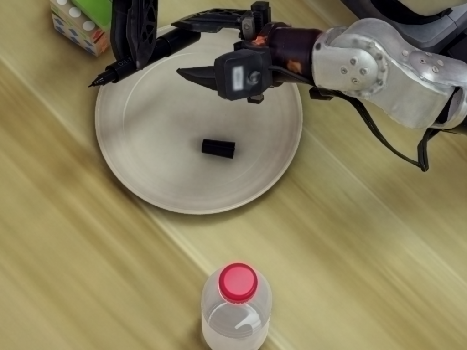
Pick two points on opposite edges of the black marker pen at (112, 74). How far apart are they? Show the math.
Real size ≈ 1.7 cm
Edge pixels: (107, 65), (116, 82)
Apparent size = √((116 - 107)² + (82 - 65)²) = 19 px
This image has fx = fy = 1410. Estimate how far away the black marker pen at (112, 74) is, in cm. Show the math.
Distance = focal length × real size / apparent size = 1410 × 1.7 / 19 = 126.2 cm
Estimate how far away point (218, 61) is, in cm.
116.3
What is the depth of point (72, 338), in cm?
127.8
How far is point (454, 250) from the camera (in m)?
1.310
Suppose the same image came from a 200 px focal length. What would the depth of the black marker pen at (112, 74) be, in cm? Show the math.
Distance = focal length × real size / apparent size = 200 × 1.7 / 19 = 17.9 cm
